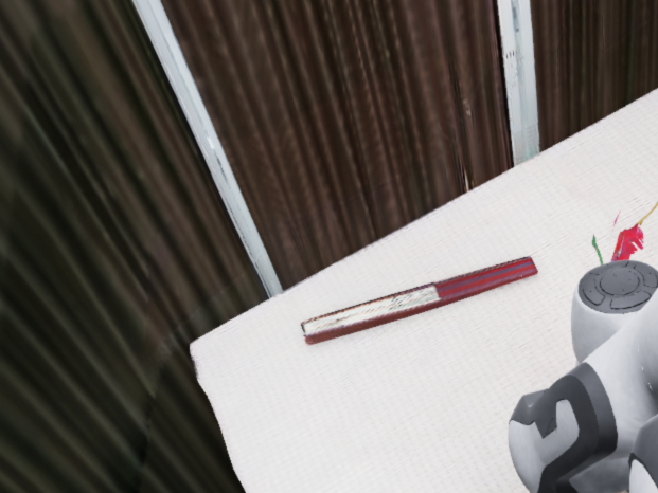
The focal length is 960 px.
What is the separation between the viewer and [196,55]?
4.112 feet

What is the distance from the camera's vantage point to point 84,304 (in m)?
1.247

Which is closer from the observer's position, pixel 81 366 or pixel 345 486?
pixel 345 486

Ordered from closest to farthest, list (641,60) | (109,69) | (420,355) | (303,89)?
(109,69) → (420,355) → (303,89) → (641,60)

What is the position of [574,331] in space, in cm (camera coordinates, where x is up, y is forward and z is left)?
(-7.5, 84.4, -21.5)

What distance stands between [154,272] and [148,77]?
287mm

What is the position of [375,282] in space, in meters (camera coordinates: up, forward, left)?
(-0.051, 1.344, -0.065)

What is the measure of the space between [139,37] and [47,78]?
130 mm

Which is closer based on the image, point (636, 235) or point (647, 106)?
point (636, 235)

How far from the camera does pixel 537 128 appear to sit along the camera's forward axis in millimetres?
1530

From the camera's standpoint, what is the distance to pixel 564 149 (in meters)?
1.412

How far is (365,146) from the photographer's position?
148.0cm

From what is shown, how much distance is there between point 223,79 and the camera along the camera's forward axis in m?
1.294

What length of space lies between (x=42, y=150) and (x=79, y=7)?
0.538 feet

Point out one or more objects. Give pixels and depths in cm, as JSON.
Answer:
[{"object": "dark red folded fan", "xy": [478, 281], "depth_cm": 129.2}]

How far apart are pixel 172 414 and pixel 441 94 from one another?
644 millimetres

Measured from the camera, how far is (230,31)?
123.7 centimetres

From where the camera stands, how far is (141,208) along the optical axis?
123.6cm
